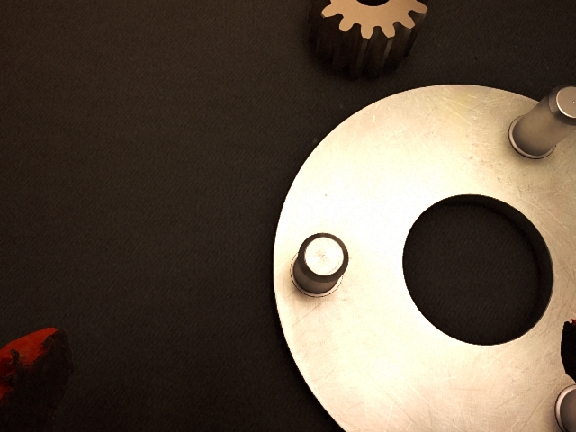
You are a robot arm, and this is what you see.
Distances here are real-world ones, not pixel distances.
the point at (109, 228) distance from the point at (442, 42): 147 mm
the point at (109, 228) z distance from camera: 168 mm
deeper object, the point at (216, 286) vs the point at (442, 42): the point at (442, 42)
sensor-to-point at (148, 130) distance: 179 mm
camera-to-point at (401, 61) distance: 189 mm
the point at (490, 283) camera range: 166 mm
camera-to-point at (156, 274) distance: 164 mm
